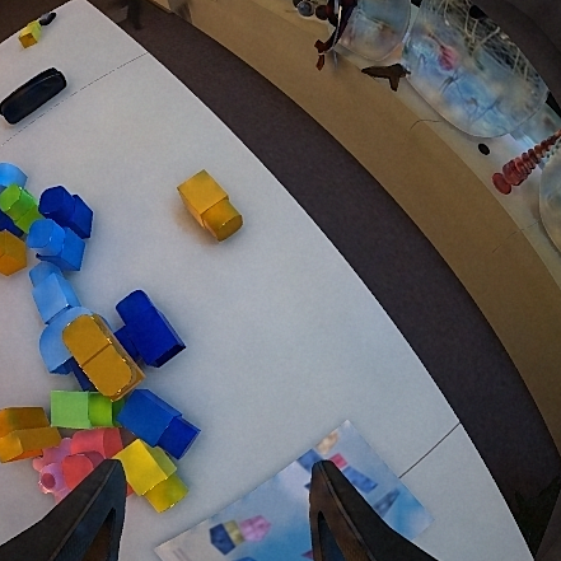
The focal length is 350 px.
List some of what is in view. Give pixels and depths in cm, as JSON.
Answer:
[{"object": "dark blue block", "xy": [70, 205], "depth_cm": 26.9}]

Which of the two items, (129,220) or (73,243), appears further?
(129,220)

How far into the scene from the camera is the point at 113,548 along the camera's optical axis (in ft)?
0.219

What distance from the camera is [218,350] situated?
281 mm

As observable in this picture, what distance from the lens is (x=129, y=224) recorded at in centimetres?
31.3

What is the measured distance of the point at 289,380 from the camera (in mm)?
276

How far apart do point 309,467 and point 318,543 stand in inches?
7.61

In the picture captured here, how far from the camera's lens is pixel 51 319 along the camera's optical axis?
250 mm

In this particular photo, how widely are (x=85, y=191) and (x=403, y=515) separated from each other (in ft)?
1.475

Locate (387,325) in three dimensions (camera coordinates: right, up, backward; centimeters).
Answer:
(9.5, -3.9, -29.5)

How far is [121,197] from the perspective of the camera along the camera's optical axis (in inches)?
12.68

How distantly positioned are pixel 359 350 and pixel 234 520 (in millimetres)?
178

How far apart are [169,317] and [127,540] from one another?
21.2 cm

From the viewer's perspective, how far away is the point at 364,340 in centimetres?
29.0

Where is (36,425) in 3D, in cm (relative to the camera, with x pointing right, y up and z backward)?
(-20.2, -12.5, -22.1)

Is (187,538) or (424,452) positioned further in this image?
(424,452)

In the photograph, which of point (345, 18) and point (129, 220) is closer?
point (129, 220)

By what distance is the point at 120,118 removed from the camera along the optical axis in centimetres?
35.7
